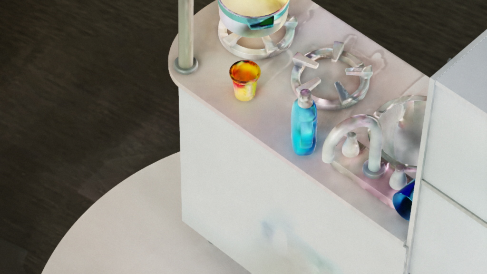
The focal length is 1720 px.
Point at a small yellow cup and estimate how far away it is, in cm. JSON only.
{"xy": [243, 83], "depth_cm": 283.7}
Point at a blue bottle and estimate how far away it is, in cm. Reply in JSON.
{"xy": [306, 132], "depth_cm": 274.3}
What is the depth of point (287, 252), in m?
2.987
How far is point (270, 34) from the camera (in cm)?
298.6
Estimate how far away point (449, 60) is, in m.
2.435
